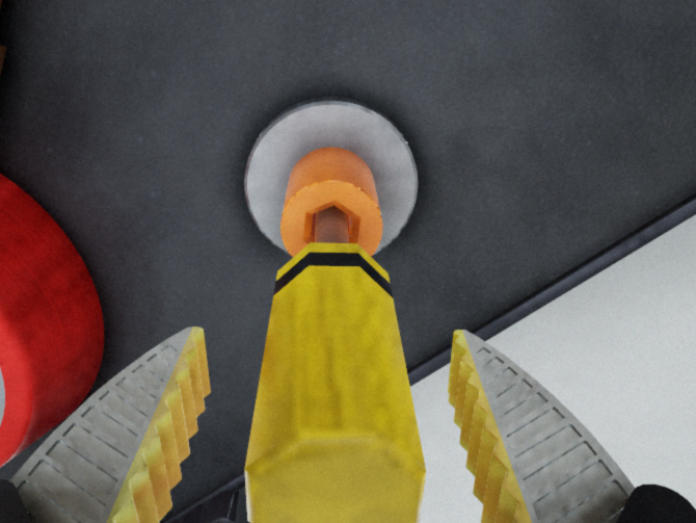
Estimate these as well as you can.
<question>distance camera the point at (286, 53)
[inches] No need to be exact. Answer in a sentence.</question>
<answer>The z-distance from the camera to the point at (286, 53) is 7 in.</answer>
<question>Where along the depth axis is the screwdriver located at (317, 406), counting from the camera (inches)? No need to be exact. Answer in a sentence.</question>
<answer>From where the picture was taken, the screwdriver located at (317, 406) is about 3 in away.</answer>
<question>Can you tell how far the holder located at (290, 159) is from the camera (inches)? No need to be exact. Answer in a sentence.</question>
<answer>Judging by eye, the holder located at (290, 159) is 7 in from the camera.</answer>
